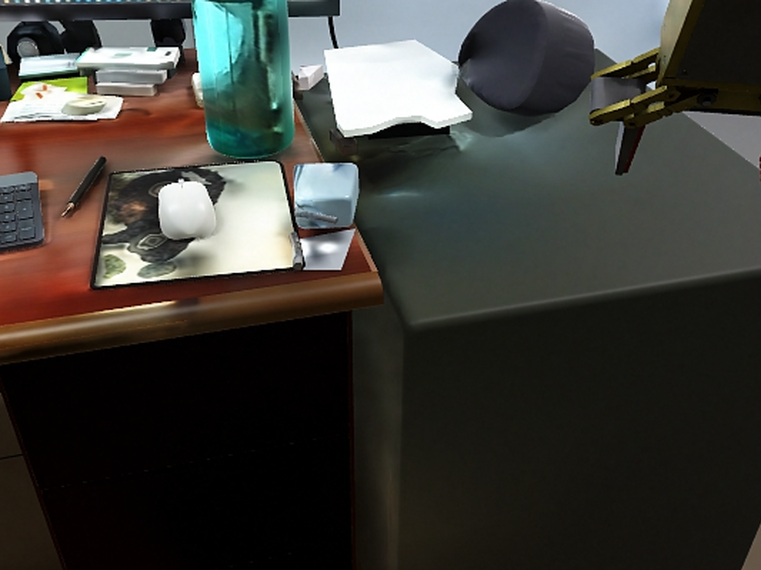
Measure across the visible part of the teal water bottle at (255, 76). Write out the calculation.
Real size: about 10.9 cm
Opposite edges: (199, 80), (291, 75)
Size in the image = sqrt((291 - 199)^2 + (80 - 75)^2) = 92 px
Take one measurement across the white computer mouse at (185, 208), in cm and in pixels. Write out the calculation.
Real size: about 5.6 cm
Opposite edges: (158, 212), (212, 205)
Size in the image = sqrt((212 - 158)^2 + (212 - 205)^2) = 54 px
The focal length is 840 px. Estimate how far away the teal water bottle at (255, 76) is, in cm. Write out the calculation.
Depth = focal length * real size / size in the image = 840 * 10.9 / 92 = 99.5 cm
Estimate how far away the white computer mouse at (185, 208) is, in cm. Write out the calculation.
Depth = focal length * real size / size in the image = 840 * 5.6 / 54 = 87.1 cm
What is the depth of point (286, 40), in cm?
98.9
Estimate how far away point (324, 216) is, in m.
0.871
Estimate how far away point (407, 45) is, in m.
1.369
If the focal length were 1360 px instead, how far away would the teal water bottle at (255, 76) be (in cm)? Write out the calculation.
Depth = focal length * real size / size in the image = 1360 * 10.9 / 92 = 161.1 cm
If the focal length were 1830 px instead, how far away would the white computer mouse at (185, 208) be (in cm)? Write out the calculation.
Depth = focal length * real size / size in the image = 1830 * 5.6 / 54 = 189.8 cm
